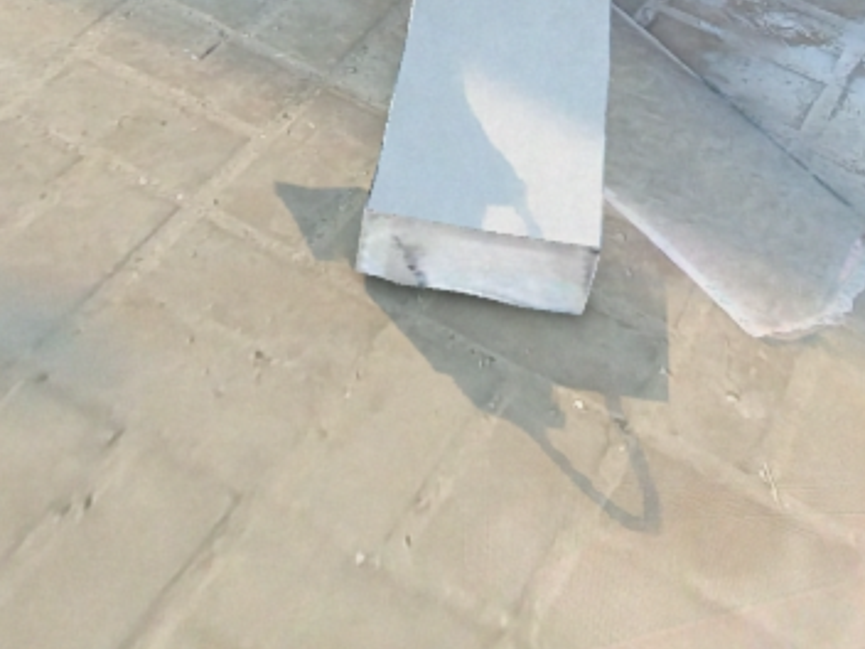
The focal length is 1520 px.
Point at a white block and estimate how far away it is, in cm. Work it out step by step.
Location: (473, 180)
Edges: (393, 89), (606, 129)
Size in the image = √((606 - 393)² + (129 - 89)²) = 217 px
Real size ≈ 19.4 cm
Depth = focal length × real size / size in the image = 1520 × 19.4 / 217 = 135.9 cm
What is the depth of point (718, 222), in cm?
141.8
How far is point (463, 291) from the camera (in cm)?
130.1
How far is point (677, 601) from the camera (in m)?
1.123
